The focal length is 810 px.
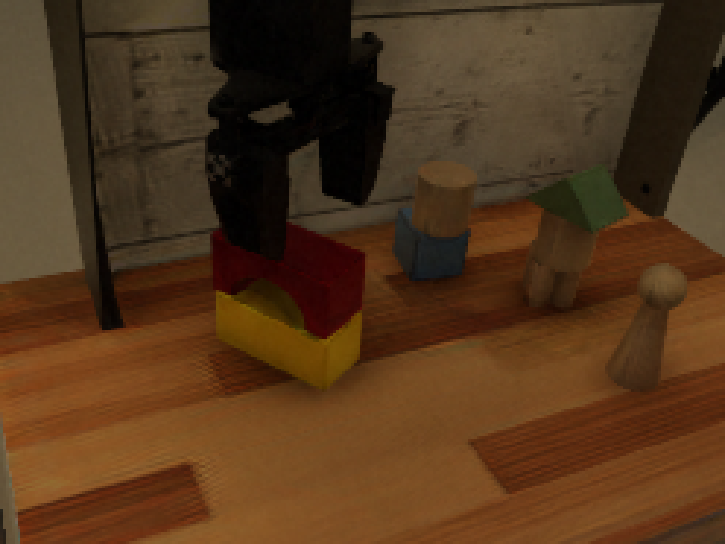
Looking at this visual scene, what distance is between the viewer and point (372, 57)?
32.6 cm

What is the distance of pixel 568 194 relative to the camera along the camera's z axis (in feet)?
1.22

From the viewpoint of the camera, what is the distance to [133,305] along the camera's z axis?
389mm

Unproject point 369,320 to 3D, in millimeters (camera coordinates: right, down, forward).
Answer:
(4, 24, 394)

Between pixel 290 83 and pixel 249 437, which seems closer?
pixel 290 83

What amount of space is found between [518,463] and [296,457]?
0.291 ft

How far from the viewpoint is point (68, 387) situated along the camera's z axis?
33.9 cm

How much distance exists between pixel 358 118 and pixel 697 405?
196mm

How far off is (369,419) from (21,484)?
5.35 inches

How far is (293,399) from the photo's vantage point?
343 mm

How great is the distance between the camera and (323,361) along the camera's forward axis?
1.110 feet

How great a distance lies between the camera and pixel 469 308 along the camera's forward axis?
40.8 centimetres

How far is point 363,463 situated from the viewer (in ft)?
1.04

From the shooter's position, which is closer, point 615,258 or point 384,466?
point 384,466

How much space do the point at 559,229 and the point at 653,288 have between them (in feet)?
0.19

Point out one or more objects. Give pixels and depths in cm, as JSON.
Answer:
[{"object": "red arch block", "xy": [340, 285], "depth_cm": 32.6}, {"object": "yellow block", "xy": [252, 326], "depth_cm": 35.3}, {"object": "wooden cylinder", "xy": [448, 200], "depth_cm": 39.4}, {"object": "green triangular block", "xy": [589, 206], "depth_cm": 37.0}, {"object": "blue block", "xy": [407, 244], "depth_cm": 42.0}]

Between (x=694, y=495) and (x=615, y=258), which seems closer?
(x=694, y=495)

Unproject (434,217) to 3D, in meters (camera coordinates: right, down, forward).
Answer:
(0.035, -0.026, 0.400)
